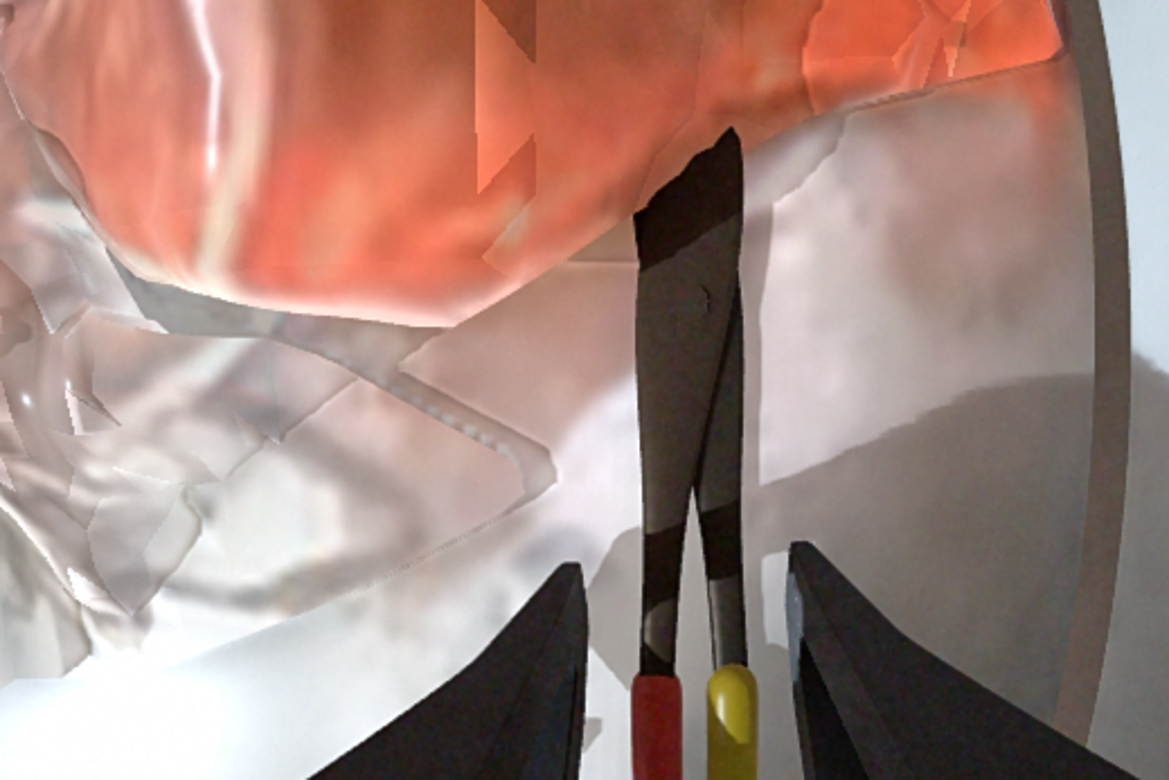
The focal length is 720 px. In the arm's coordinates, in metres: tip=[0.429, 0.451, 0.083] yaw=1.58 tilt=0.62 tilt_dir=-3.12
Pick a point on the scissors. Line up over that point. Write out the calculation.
Scissors: pixel (685, 215)
Going straight down, the gripper lands at: (685, 578)
Error right in the picture ≈ 0.002 m
Error up in the picture ≈ 0.058 m
Picture right, in the arm's axes = (cos(yaw), sin(yaw)) = (cos(1.58), sin(1.58)) = (-0.009, 1.000)
Picture up, in the arm's axes = (-sin(yaw), cos(yaw)) = (-1.000, -0.009)
Move = error right × picture right + error up × picture up = 0.002 × (-0.009, 1.000) + 0.058 × (-1.000, -0.009) = (-0.058, 0.001) m
Goal = tip + move = (0.429, 0.451) + (-0.058, 0.001) = (0.371, 0.452) m
Length of the move = √((-0.058)² + 0.001²) = 0.058 m
Lined up before moving (within 0.02 m)? 0.058 ≥ 0.02, so no
